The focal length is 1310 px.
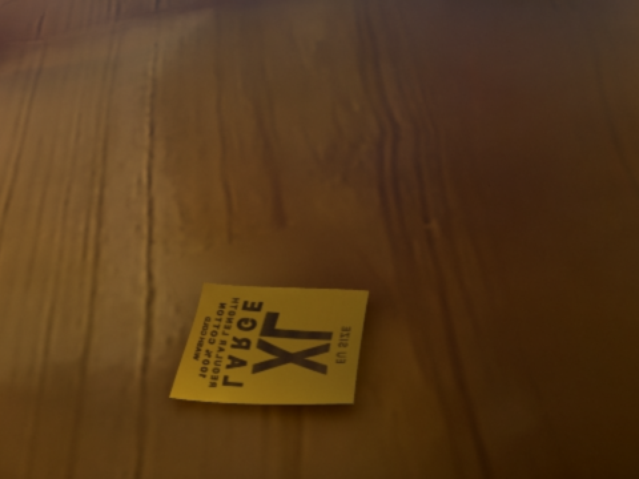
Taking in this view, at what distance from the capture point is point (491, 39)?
0.40 m

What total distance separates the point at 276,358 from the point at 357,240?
0.05m

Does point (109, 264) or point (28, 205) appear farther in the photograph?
point (28, 205)

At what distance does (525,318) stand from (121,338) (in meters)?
0.09

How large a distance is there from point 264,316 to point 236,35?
0.14 meters

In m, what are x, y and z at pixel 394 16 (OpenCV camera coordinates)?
(0.024, -0.070, 0.414)

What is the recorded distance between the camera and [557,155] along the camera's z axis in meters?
0.34

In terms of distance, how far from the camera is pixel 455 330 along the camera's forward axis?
28.8cm

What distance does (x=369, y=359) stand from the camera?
0.28 meters

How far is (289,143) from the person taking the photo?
354mm

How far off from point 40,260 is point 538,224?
12.1 cm

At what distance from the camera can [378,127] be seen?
0.36 meters

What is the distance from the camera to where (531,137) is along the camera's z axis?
1.156 ft

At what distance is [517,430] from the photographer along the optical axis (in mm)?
262

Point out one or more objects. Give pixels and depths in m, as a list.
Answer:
- yellow label (305, 359): 0.279 m

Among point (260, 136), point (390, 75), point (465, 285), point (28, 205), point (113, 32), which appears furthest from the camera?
point (113, 32)

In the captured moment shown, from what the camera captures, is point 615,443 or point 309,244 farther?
point 309,244

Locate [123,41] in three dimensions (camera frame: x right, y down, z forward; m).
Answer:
(-0.061, -0.061, 0.406)
